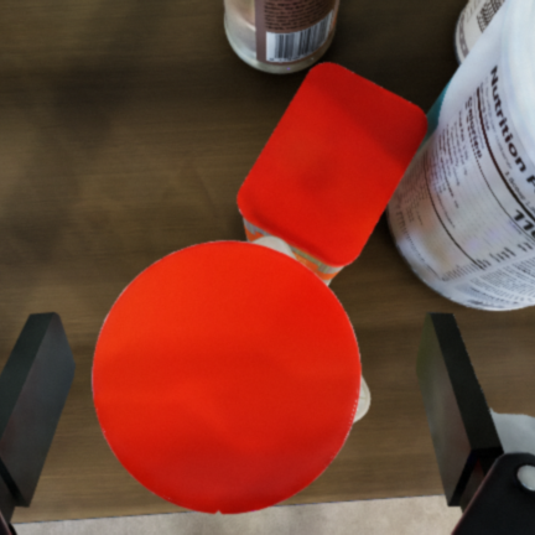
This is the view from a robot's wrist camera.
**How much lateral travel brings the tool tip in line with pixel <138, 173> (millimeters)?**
58mm left

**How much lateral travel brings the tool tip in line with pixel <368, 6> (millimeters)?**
57mm right

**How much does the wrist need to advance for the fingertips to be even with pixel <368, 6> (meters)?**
0.195m

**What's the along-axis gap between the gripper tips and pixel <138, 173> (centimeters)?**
13.0cm

